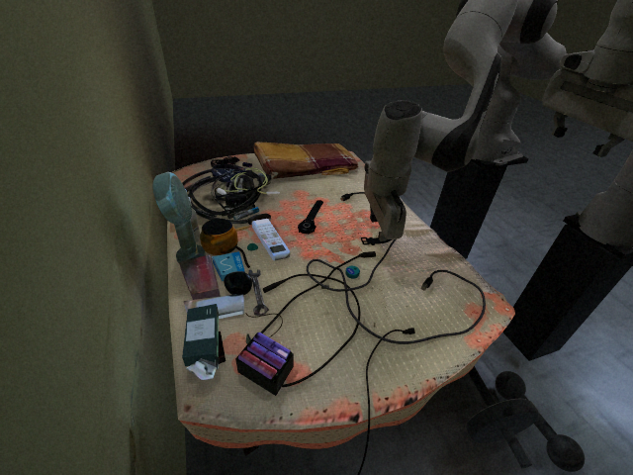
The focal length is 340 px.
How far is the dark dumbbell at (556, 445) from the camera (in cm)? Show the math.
Actual size ≈ 6.9 cm
Edges: (548, 456), (564, 435)
Size in pixels = √((564 − 548)² + (456 − 435)²) = 26 px
Distance = focal length × actual size ÷ size in pixels = 340 × 6.9 ÷ 26 = 90.2 cm
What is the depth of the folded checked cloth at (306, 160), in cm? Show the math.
Actual size ≈ 33.4 cm
Edges: (258, 160), (357, 162)
Size in pixels = √((357 − 258)² + (162 − 160)²) = 99 px
Distance = focal length × actual size ÷ size in pixels = 340 × 33.4 ÷ 99 = 114.7 cm
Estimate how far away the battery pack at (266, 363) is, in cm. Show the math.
Actual size ≈ 8.4 cm
Edges: (243, 349), (287, 375)
Size in pixels = √((287 − 243)² + (375 − 349)²) = 51 px
Distance = focal length × actual size ÷ size in pixels = 340 × 8.4 ÷ 51 = 56.0 cm
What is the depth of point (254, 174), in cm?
101.4
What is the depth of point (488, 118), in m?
1.165
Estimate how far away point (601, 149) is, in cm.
60.6
